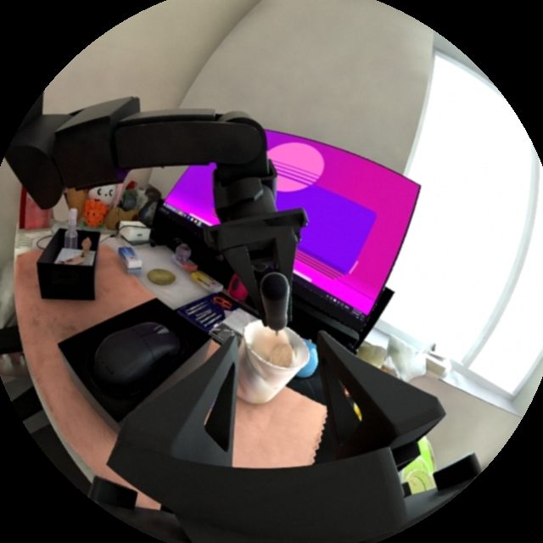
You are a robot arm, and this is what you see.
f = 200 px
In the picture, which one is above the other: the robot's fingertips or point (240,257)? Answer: point (240,257)
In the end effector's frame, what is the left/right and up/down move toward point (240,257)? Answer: left by 2.9 centimeters, up by 2.0 centimeters
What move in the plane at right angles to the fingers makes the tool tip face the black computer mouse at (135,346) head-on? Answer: left by 14.7 centimeters, down by 6.1 centimeters
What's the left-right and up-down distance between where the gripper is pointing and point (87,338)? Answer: left by 21.4 centimeters, down by 5.2 centimeters
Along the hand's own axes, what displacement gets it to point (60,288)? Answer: left by 36.0 centimeters, down by 3.1 centimeters, forward by 9.9 centimeters
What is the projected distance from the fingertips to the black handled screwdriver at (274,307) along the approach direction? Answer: 3.7 centimeters
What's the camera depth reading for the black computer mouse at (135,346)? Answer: 16.9 centimeters
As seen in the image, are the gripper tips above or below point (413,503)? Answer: above
